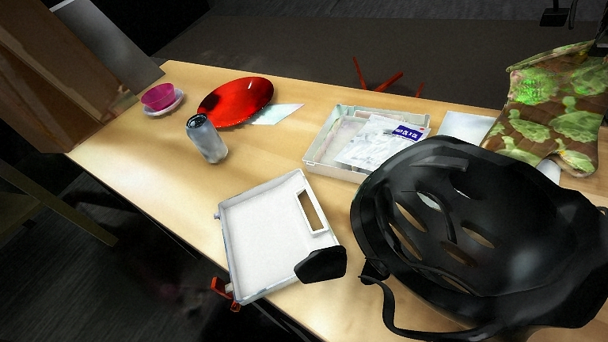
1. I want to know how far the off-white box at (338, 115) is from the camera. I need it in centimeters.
75.0 cm
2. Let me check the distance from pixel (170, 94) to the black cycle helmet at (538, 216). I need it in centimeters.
103.5 cm
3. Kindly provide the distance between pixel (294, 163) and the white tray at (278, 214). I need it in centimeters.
14.6 cm
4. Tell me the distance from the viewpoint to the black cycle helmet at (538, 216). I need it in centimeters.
35.3 cm
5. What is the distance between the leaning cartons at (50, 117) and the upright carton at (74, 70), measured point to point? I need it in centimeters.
17.1 cm
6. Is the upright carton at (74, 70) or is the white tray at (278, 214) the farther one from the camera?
The upright carton
